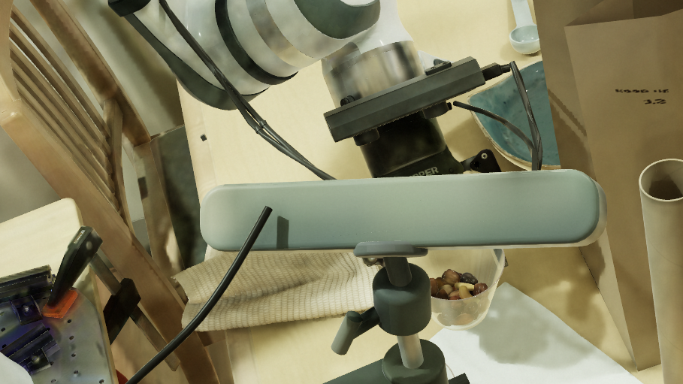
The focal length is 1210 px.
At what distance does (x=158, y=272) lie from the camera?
5.566ft

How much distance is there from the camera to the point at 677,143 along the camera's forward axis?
37.52 inches

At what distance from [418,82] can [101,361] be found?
472 mm

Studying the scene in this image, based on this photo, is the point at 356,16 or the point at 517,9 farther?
the point at 517,9

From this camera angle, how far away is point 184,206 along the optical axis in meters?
1.855

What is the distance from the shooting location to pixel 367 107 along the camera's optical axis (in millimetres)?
1000

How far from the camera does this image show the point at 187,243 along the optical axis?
179.5 cm

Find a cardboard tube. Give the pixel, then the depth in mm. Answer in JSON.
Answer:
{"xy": [681, 357], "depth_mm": 978}

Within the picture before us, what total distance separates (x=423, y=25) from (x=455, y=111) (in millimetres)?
178

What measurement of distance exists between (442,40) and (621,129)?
0.581 meters

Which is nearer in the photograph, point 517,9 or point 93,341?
point 93,341

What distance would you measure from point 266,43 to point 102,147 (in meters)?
0.924

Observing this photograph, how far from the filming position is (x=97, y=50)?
6.400 ft

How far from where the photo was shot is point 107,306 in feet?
4.532

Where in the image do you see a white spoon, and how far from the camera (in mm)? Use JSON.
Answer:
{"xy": [527, 39], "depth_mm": 1458}

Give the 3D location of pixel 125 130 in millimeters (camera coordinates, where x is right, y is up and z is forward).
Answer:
(-365, 104, 2042)

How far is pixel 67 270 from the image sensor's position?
4.306 ft

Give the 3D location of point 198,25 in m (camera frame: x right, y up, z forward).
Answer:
(-0.122, 0.142, 1.031)

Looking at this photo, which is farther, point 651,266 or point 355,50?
point 355,50
